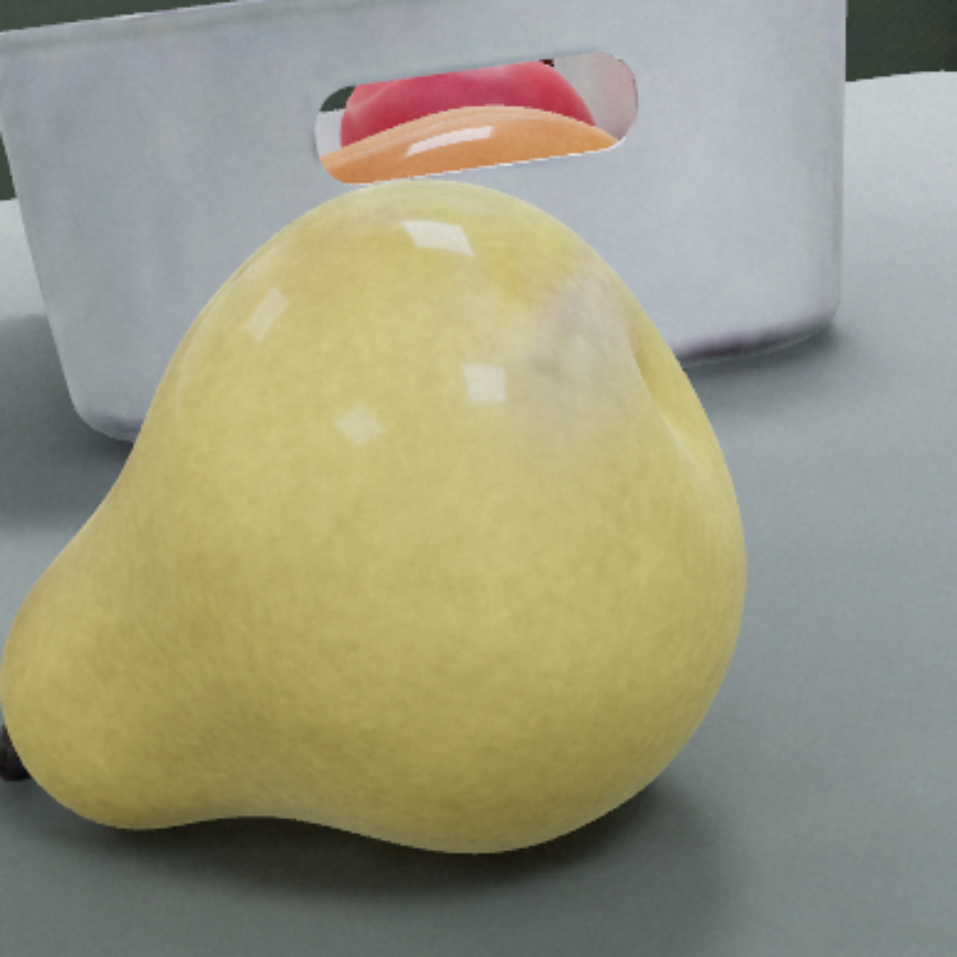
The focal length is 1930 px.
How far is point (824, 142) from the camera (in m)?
0.429
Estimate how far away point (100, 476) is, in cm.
40.2
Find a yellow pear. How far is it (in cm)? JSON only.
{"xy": [419, 431], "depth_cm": 17.4}
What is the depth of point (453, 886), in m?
0.200
